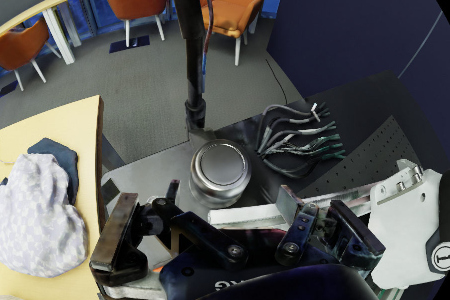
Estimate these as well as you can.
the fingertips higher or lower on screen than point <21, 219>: higher
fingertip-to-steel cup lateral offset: 0.005 m left
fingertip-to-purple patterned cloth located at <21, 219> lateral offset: 0.322 m left
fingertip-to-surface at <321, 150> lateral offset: 0.164 m right
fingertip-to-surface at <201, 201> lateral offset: 0.025 m left
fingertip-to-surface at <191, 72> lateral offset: 0.037 m left
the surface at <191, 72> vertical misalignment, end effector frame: 0.110 m up
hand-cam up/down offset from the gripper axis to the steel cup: 0.008 m up
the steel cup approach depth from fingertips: 0.032 m
